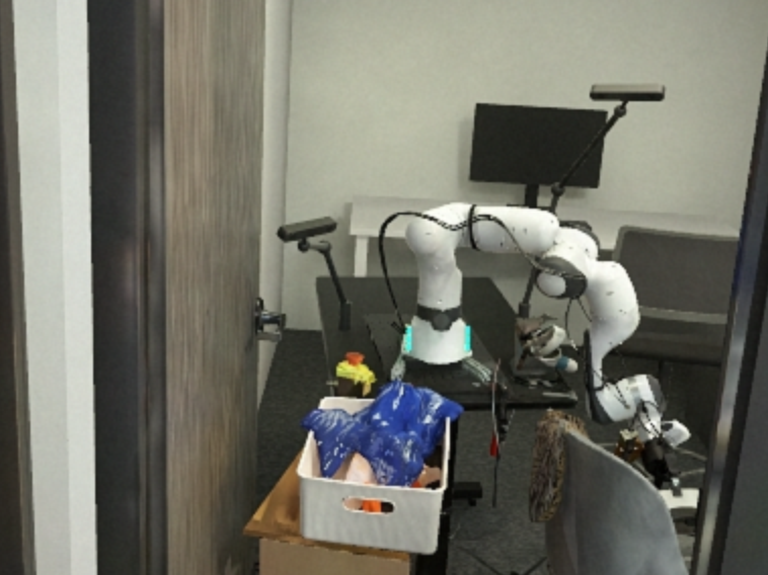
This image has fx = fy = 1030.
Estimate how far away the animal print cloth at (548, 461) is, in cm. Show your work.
Real span ~ 23.2 cm
Edge pixels: (529, 508), (569, 415)
Span in pixels = sqrt((569 - 529)**2 + (508 - 415)**2) = 101 px
Depth = focal length * real span / span in pixels = 1030 * 23.2 / 101 = 236.6 cm
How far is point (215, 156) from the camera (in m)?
1.926
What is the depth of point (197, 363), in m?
1.880
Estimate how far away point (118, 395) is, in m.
1.571
